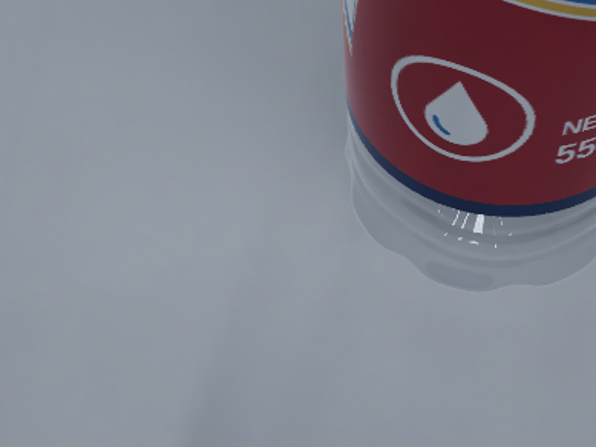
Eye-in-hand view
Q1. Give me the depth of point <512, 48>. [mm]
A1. That's 193 millimetres.

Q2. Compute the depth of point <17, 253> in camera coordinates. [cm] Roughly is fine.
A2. Somewhere near 28 centimetres.

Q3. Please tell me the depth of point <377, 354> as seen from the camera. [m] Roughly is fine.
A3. It's about 0.26 metres away.

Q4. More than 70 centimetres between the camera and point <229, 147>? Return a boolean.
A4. False

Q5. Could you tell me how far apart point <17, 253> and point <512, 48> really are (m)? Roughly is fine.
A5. About 0.13 metres apart.

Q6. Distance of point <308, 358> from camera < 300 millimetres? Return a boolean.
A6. True

